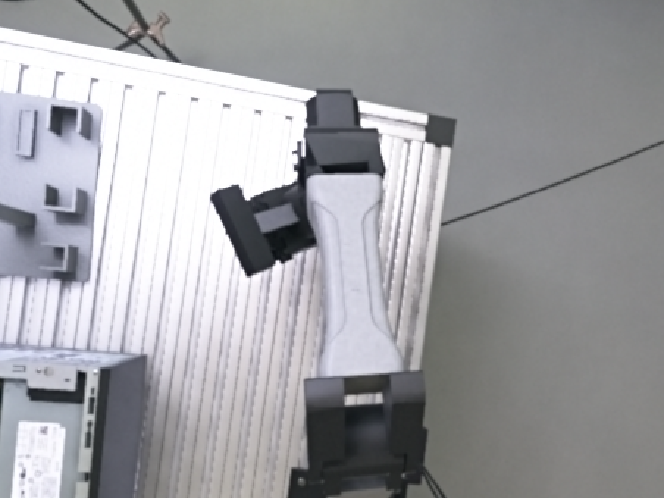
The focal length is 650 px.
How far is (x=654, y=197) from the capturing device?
5.783 feet

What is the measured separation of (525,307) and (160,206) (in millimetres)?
1143

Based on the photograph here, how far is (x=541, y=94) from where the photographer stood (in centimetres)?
176.6

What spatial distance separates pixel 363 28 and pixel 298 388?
1.165m

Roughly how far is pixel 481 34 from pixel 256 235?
1.315m

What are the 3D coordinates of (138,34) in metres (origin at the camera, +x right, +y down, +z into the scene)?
(-0.403, -0.456, 1.542)

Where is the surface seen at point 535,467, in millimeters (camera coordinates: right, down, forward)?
(563, 603, 1693)

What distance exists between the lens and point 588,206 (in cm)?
175.1

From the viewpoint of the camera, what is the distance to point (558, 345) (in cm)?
172.0

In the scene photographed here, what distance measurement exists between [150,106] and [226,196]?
0.277 meters

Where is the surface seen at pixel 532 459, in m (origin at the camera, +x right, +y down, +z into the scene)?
(0.555, 0.578, 1.695)

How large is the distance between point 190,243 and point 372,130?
370 millimetres

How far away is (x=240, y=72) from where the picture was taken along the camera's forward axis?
1.730m

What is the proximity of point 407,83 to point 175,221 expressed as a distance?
1031 mm

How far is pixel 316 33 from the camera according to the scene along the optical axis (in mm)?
1746

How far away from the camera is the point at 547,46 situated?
1.776m

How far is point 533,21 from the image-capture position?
70.02 inches

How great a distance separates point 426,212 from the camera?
0.909 metres
